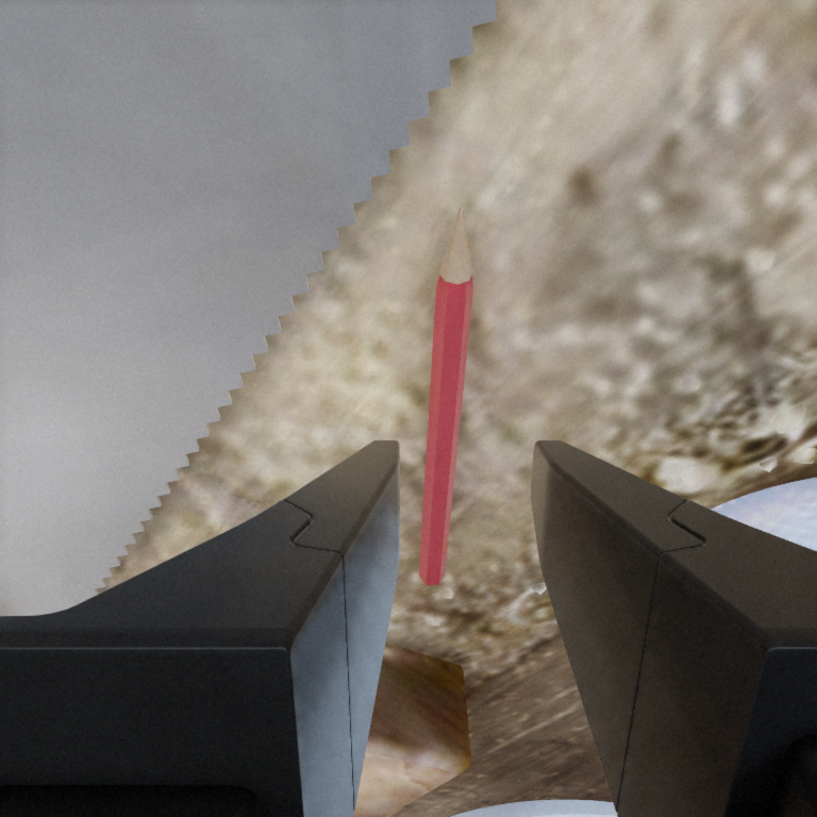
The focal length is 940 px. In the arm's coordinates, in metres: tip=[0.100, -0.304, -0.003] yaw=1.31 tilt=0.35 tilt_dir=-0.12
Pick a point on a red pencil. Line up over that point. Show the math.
Red pencil: at (445, 387)
Spot straight below the gripper: (454, 355)
Gap right in the picture ~ -0.002 m
Gap up in the picture ~ -0.008 m
Picture right, in the arm's axes = (cos(yaw), sin(yaw)) = (cos(1.31), sin(1.31)) = (0.258, 0.966)
Picture up, in the arm's axes = (-sin(yaw), cos(yaw)) = (-0.966, 0.258)
Move = gap right * picture right + gap up * picture up = -0.002 * (0.258, 0.966) + (-0.008) * (-0.966, 0.258) = (0.007, -0.004) m
New position = tip + move = (0.100, -0.304) + (0.007, -0.004) = (0.107, -0.308) m
Distance to move = sqrt(0.007**2 + (-0.004)**2) = 0.008 m
Lined up before the move (within 0.02 m)? 0.008 < 0.02, so yes
